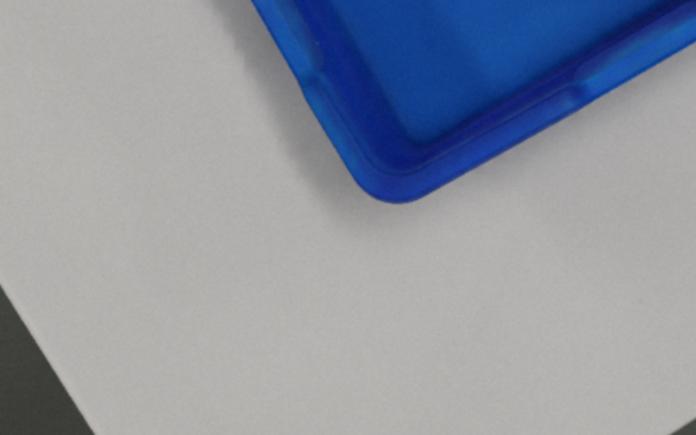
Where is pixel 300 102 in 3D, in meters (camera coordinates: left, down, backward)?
(0.026, -0.062, -1.429)

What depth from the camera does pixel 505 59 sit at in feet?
4.618

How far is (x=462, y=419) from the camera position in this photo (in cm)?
141.7

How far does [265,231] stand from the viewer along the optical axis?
143.3 centimetres

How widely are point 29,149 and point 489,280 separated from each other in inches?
10.41

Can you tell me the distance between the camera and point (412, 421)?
1.421 meters

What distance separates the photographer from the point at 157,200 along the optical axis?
144.3cm

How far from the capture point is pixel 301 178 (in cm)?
142.9

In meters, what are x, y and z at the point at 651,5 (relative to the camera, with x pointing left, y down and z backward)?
(-0.160, -0.112, -1.393)

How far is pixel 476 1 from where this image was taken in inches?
55.50

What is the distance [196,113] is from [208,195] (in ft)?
0.149

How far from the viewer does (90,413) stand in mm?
1450

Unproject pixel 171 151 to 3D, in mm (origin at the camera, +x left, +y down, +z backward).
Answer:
(96, -36, -1441)

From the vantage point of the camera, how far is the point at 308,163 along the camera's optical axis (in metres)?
1.429
